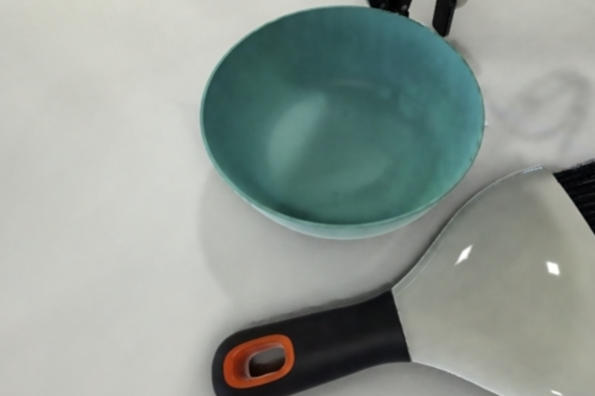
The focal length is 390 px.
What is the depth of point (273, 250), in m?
0.255
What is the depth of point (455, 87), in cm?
26.5
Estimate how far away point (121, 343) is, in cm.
22.5
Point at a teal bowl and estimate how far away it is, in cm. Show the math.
Pixel: (364, 162)
Edges: (253, 207), (431, 29)
Apparent span = sqrt((431 - 253)^2 + (207 - 29)^2) = 252 px
Physical span: about 16.9 cm
Depth = focal length * physical span / apparent span = 390 * 16.9 / 252 = 26.2 cm
